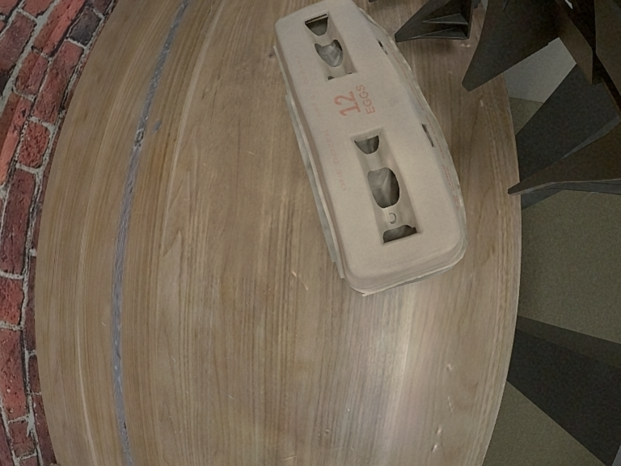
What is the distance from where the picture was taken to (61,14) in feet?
1.168

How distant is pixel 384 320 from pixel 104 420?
442mm

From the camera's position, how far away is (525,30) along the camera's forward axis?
0.112 m

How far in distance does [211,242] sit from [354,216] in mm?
173

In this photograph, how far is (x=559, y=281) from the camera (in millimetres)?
934

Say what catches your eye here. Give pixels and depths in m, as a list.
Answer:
- egg carton (363, 160): 0.228 m

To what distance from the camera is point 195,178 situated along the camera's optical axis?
33.1cm

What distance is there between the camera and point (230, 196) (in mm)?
317

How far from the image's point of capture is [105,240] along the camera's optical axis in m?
0.355

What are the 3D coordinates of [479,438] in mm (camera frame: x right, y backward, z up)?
(174, -226, -211)

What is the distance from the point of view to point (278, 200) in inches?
11.99

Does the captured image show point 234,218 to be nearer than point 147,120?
Yes

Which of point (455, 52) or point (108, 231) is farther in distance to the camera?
point (108, 231)

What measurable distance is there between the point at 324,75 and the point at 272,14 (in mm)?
215

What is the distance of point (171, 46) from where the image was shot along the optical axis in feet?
1.252

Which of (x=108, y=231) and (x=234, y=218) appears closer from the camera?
(x=234, y=218)

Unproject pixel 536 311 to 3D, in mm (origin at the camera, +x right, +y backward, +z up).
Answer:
(907, -946, -313)

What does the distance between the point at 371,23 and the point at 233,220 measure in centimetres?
24.9
